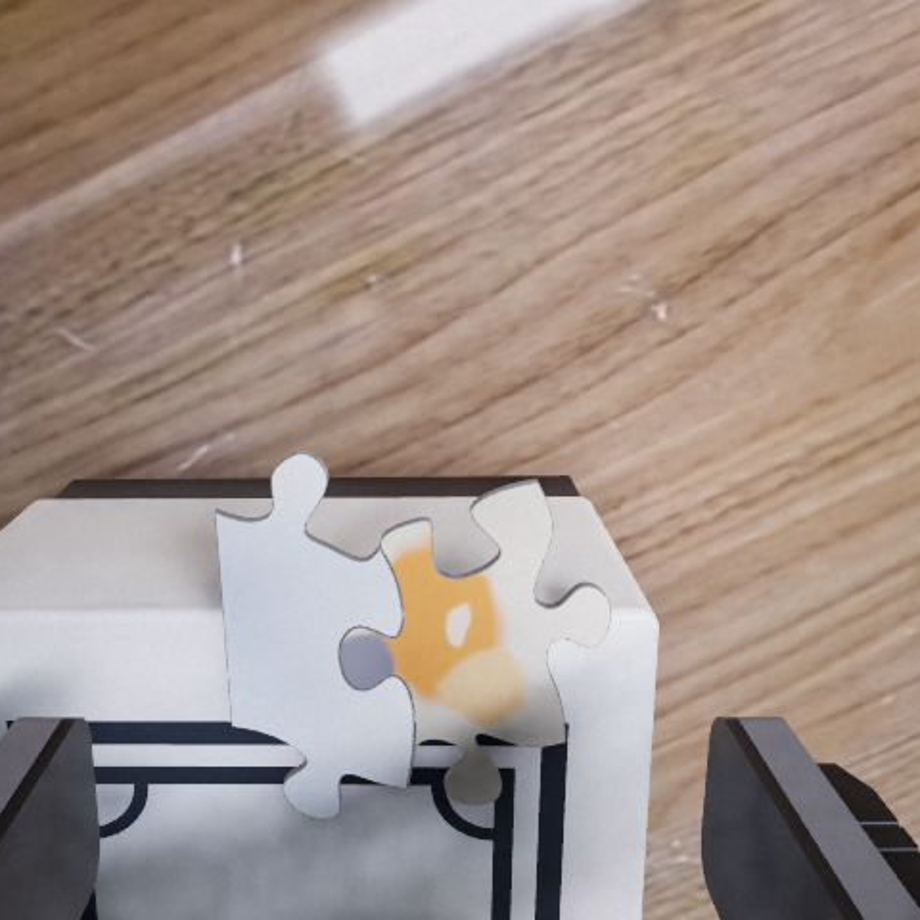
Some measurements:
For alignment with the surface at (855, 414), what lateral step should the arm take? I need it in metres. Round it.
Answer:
Right: 0.10 metres
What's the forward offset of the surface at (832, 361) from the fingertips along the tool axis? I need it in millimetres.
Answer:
121 millimetres
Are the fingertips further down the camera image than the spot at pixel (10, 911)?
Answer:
No
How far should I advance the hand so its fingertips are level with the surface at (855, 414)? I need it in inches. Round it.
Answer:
5 inches
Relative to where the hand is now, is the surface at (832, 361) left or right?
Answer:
Right
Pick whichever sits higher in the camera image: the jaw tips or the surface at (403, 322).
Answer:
The surface at (403, 322)
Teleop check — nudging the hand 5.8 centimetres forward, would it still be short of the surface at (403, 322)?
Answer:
Yes
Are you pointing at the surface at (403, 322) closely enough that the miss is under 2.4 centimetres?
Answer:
No
